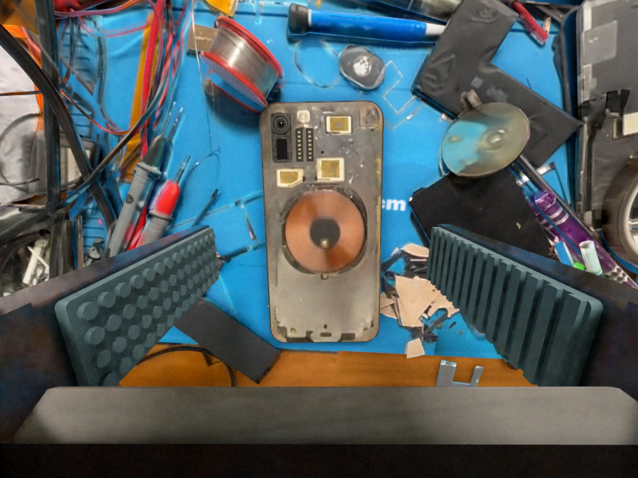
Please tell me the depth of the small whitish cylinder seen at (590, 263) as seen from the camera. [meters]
~0.145 m

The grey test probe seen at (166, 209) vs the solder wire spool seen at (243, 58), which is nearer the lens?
the solder wire spool

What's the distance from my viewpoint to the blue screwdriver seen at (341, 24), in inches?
~5.3 in

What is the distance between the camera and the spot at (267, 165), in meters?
~0.149 m

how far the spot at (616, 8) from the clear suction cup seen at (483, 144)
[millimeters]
~93 mm

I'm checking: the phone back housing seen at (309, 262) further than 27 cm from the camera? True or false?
false

